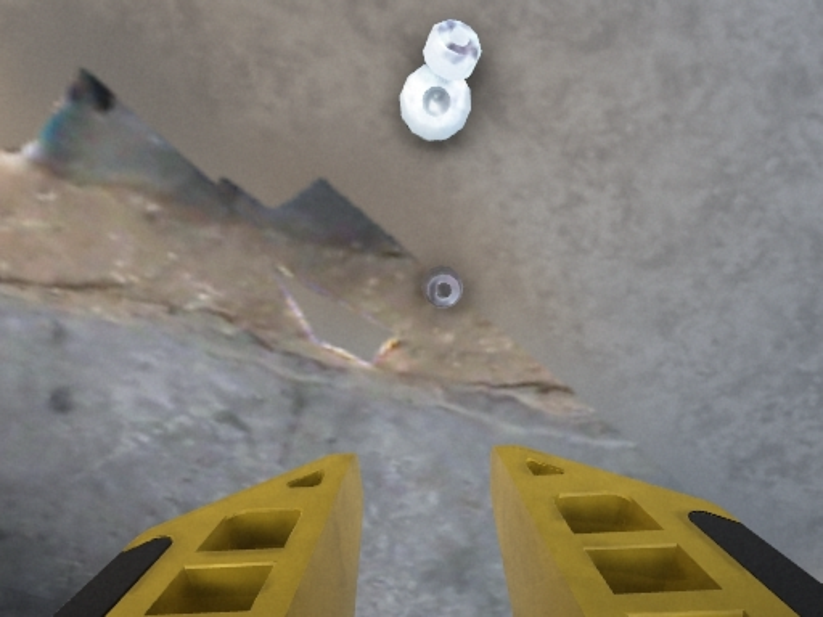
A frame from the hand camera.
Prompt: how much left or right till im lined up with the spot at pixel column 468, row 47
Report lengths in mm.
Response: right 14mm

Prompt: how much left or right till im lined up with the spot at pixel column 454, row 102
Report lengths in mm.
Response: right 11mm

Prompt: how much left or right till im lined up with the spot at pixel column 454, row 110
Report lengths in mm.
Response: right 11mm

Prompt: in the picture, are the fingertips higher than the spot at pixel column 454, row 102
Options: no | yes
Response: no

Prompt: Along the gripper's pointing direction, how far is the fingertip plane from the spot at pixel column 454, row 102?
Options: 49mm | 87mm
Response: 87mm

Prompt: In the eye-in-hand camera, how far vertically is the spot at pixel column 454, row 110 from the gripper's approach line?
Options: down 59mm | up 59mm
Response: up 59mm

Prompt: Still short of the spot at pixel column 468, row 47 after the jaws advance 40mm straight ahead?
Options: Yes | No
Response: Yes

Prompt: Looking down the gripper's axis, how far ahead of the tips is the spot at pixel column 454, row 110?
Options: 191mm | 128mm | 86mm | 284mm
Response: 86mm

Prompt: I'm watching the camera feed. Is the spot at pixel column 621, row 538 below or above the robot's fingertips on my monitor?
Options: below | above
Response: below

